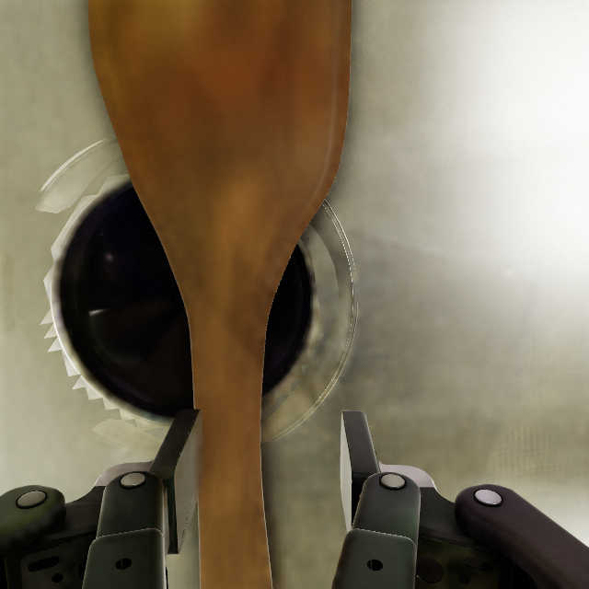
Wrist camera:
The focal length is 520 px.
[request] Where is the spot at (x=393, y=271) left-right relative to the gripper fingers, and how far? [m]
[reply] Right by 0.040 meters.
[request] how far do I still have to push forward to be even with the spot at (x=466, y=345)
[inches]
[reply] 1.0 inches.
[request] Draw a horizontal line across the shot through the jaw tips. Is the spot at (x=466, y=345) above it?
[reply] Yes.
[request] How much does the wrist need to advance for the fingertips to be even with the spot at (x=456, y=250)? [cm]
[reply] 2.6 centimeters.
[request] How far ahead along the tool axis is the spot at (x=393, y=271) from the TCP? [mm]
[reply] 26 millimeters.
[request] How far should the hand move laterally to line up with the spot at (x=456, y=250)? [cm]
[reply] Right by 6.0 centimeters.
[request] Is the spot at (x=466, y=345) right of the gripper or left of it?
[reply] Right.
